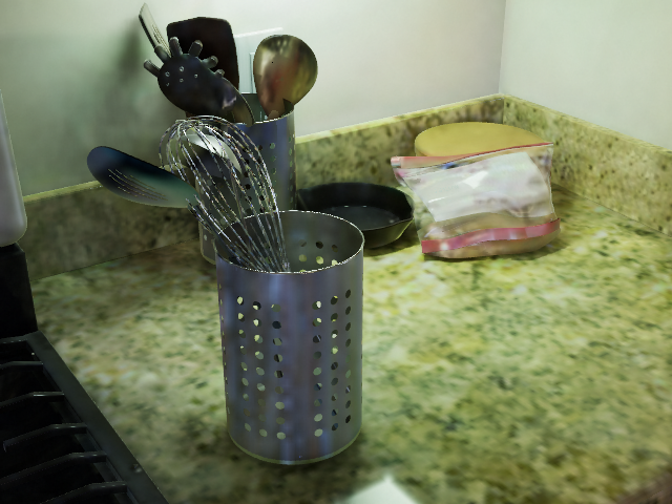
**Which of pixel 587,41 and the slotted spoon seen at 144,171 is the camera farther from?**
Pixel 587,41

**From the camera, how far is the shiny brown spoon seen at 273,64 in inches?**
About 43.3 inches

**What's the distance to the silver wire whisk seen at 211,127 from the camera position in inches?**
About 29.1 inches

**Pixel 249,89 — depth in inches?**
About 45.7 inches

**How far from the camera would you say the stove grate seen at 95,431 is in inches?**
About 31.0 inches

